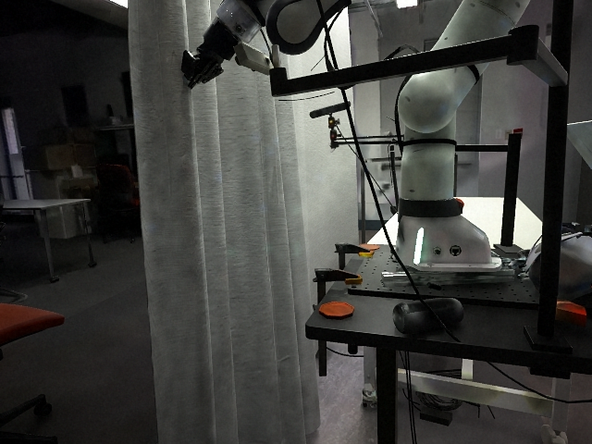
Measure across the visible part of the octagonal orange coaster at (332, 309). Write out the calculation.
Actual size ≈ 6.4 cm
Opposite edges: (319, 309), (353, 312)
Size in the image = √((353 - 319)² + (312 - 309)²) = 34 px
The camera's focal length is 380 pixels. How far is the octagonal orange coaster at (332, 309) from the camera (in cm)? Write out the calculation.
Depth = focal length × actual size / size in the image = 380 × 6.4 / 34 = 71.5 cm
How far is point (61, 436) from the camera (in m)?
1.630
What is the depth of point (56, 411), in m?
1.794
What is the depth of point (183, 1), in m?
0.827
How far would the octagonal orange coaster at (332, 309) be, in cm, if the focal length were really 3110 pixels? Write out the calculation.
Depth = focal length × actual size / size in the image = 3110 × 6.4 / 34 = 585.4 cm
